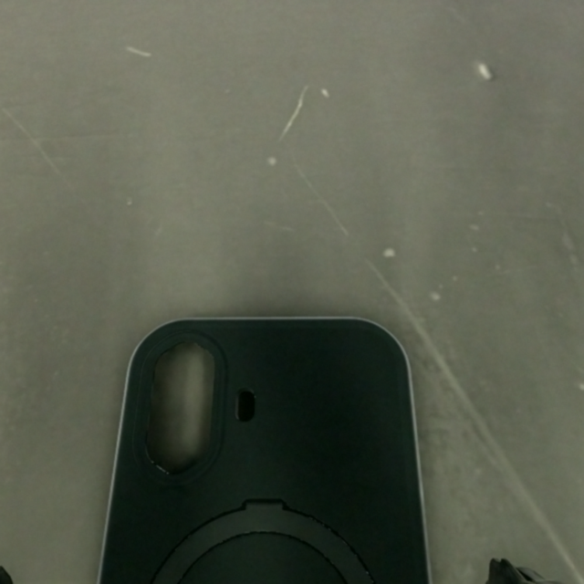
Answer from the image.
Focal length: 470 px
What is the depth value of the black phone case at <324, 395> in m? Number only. 0.123
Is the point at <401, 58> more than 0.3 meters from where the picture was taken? No
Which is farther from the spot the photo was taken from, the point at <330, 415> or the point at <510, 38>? point at <510, 38>
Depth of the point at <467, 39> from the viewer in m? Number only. 0.192
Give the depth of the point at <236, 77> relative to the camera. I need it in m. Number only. 0.187
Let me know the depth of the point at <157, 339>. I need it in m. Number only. 0.130
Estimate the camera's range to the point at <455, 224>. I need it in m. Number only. 0.158
